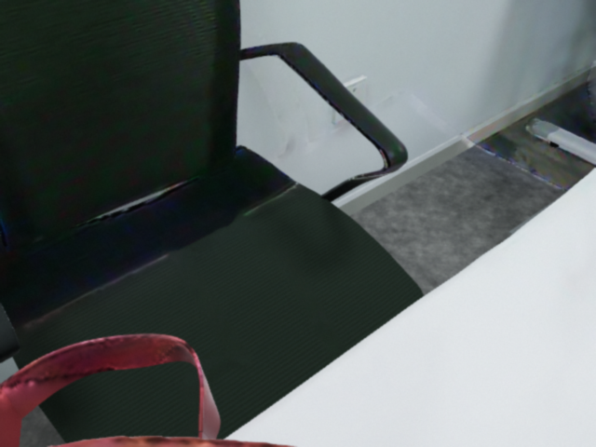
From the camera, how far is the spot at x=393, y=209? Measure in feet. about 5.9 ft
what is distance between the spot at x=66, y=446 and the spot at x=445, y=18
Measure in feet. about 5.0 ft
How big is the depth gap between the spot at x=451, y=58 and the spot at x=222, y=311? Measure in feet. about 2.6 ft
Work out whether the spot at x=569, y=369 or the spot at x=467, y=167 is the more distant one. the spot at x=467, y=167
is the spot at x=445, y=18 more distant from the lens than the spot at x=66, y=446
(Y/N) Y
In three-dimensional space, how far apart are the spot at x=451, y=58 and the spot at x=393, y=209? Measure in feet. about 1.3 ft
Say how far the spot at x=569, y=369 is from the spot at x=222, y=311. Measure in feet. about 1.7 ft
